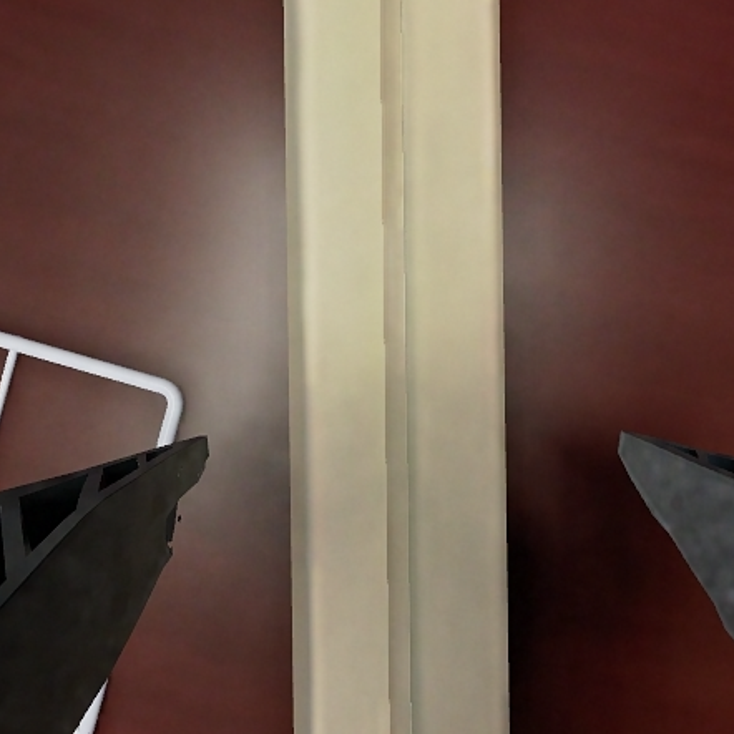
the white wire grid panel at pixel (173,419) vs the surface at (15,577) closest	The surface at (15,577)
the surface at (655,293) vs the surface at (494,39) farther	The surface at (655,293)
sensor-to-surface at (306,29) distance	140 mm
